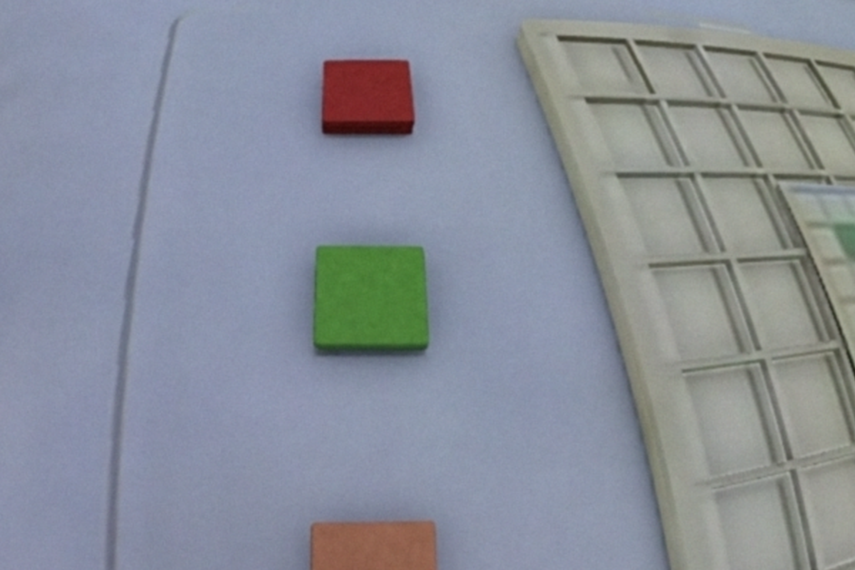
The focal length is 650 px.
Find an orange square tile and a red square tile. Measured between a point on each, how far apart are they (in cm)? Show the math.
Orange square tile: at (369, 559), depth ≈ 12.5 cm
Red square tile: at (372, 93), depth ≈ 17.7 cm
Offset across the image ≈ 11.2 cm
Depth offset = 17.7 - 12.5 = 5.2 cm
Straight-line distance = √(offset across the image² + depth offset²) = √(11.2² + 5.2²) = 12.3 cm
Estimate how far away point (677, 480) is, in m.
0.126
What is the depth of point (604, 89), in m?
0.182
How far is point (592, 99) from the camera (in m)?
0.177
